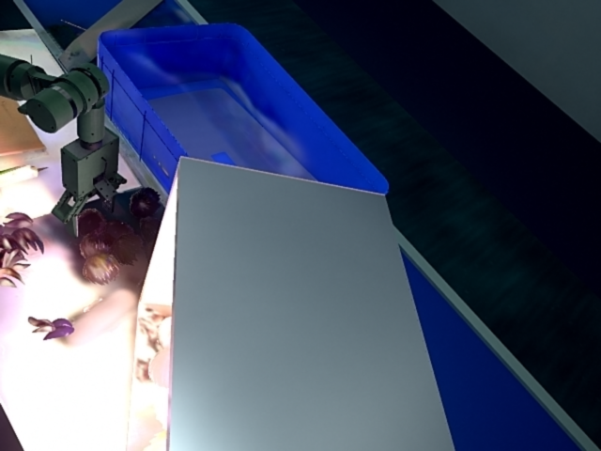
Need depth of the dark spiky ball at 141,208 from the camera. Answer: 1.21 m
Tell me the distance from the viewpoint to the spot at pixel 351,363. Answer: 0.72 m
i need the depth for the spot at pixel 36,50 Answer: 1.48 m
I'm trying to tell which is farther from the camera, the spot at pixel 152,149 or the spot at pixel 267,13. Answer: the spot at pixel 267,13
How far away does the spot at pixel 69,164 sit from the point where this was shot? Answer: 0.98 m
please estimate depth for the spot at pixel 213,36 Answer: 1.57 m
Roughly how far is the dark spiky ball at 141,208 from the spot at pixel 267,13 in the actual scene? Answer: 1.09 m
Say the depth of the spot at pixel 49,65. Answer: 1.46 m
